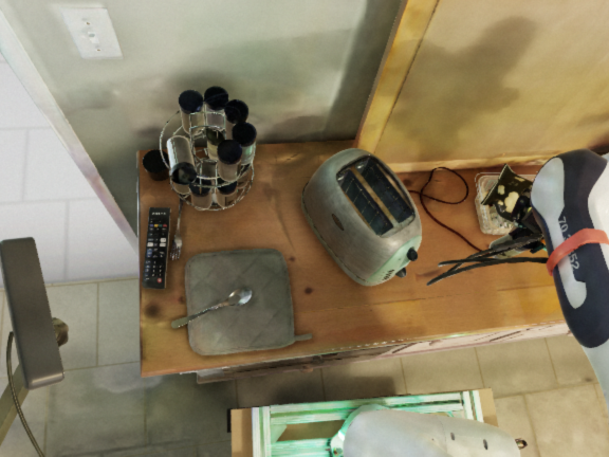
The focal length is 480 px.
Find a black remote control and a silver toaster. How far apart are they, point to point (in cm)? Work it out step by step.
Black remote control: at (158, 231), depth ≈ 99.7 cm
Silver toaster: at (343, 215), depth ≈ 91.4 cm
Difference in the image plane ≈ 37.9 cm
Depth difference = 99.7 - 91.4 = 8.3 cm
Distance = √(difference in the image plane² + depth difference²) = √(37.9² + 8.3²) = 38.8 cm
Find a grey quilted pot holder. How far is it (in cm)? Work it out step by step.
Location: (206, 281)
Edges: (241, 249), (252, 351)
Apparent size = √((252 - 241)² + (351 - 249)²) = 103 px
Actual size ≈ 21.2 cm
Distance from the camera = focal length × actual size / apparent size = 480 × 21.2 / 103 = 98.8 cm
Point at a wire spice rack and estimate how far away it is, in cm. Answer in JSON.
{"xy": [204, 166], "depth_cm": 108.7}
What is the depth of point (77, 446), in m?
1.626
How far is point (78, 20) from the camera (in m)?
0.745
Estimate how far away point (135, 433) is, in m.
1.667
